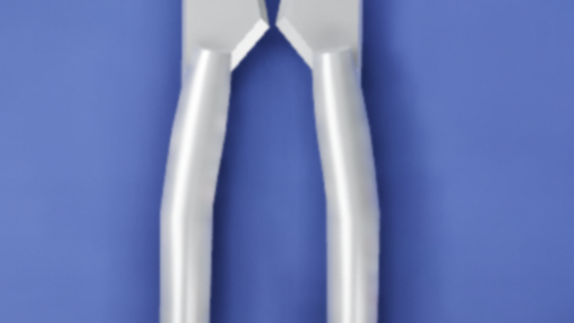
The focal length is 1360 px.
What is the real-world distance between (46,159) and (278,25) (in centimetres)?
2.7

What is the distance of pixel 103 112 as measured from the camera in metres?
0.13

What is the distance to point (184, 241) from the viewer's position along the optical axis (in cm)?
12.9

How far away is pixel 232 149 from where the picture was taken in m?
0.14

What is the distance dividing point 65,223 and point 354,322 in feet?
0.10

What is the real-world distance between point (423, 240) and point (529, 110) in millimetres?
17

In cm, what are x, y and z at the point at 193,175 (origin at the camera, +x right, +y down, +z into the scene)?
(-0.9, 0.1, 12.7)

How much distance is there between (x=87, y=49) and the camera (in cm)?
13.2

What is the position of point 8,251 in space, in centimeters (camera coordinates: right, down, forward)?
(-2.8, 0.9, 13.8)

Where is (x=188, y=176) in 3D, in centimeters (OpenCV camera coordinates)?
(-0.9, 0.1, 12.7)

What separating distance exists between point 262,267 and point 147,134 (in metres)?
0.02

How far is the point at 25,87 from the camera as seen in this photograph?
0.435 ft

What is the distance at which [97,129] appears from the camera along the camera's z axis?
0.440 ft

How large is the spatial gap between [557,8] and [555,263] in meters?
0.03

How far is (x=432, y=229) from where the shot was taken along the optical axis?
0.452 feet

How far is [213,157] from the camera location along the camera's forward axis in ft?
0.42

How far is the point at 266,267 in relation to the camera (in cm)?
13.9
